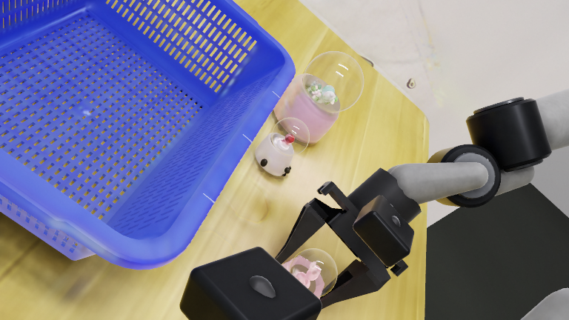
The camera is separated from the small white snow globe at (272, 150) by 53.5 cm.
The estimated depth of the blue plastic basket from the camera is 43.3 cm.
